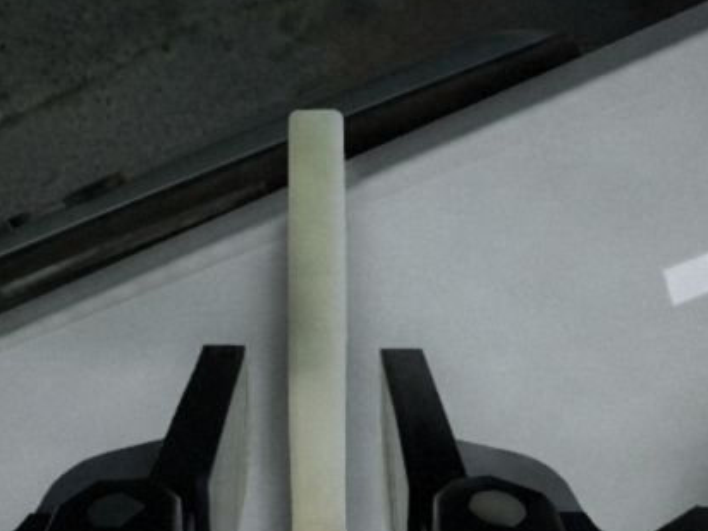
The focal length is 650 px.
1. Depth estimate for the spot at pixel [640, 74], please.
a. 2.2 in
b. 21.8 in
c. 10.2 in
d. 4.7 in
d. 4.7 in
2. Depth estimate for the spot at pixel [397, 112], please.
a. 6.3 in
b. 3.7 in
a. 6.3 in
3. Depth estimate for the spot at pixel [251, 337], please.
a. 2.9 in
b. 1.6 in
c. 0.9 in
d. 5.2 in
d. 5.2 in
4. Depth estimate for the spot at pixel [136, 121], please.
a. 24.9 in
b. 59.1 in
c. 38.3 in
c. 38.3 in
